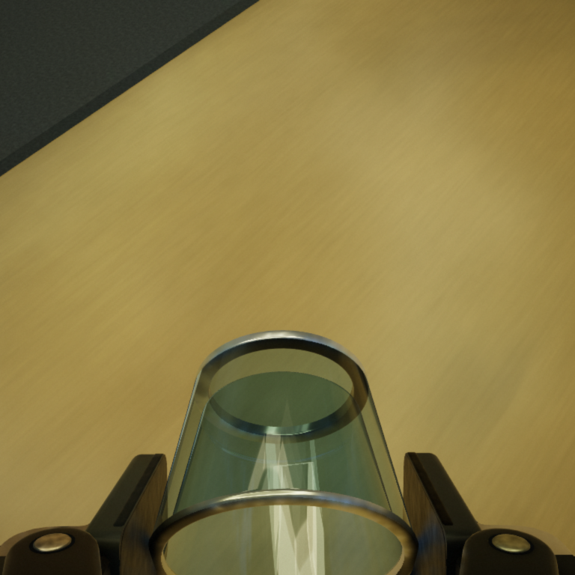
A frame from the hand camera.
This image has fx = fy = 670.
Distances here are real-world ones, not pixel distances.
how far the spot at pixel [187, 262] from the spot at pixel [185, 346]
~37 mm

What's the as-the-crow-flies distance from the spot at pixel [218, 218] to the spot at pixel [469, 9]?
~188 mm

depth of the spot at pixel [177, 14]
~1663 mm

